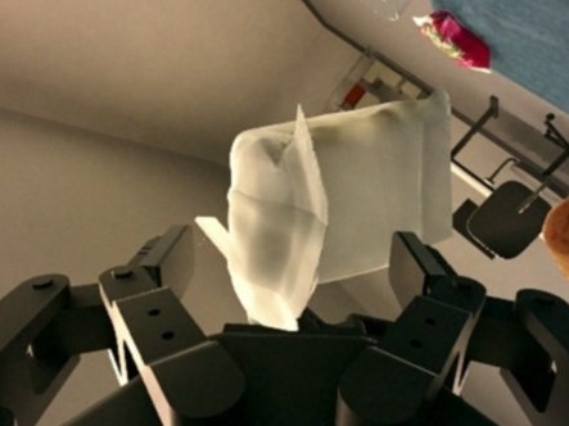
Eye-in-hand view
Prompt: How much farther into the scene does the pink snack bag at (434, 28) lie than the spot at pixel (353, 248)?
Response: 41.0 centimetres

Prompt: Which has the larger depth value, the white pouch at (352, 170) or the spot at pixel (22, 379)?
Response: The white pouch at (352, 170)

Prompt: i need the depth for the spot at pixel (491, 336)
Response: 10.2 centimetres

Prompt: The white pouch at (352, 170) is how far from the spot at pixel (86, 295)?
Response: 14.6 centimetres

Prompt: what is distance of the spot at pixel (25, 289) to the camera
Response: 9.9 centimetres

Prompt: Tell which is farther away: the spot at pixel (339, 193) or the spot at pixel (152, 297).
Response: The spot at pixel (339, 193)

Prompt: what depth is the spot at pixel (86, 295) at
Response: 10.6 centimetres

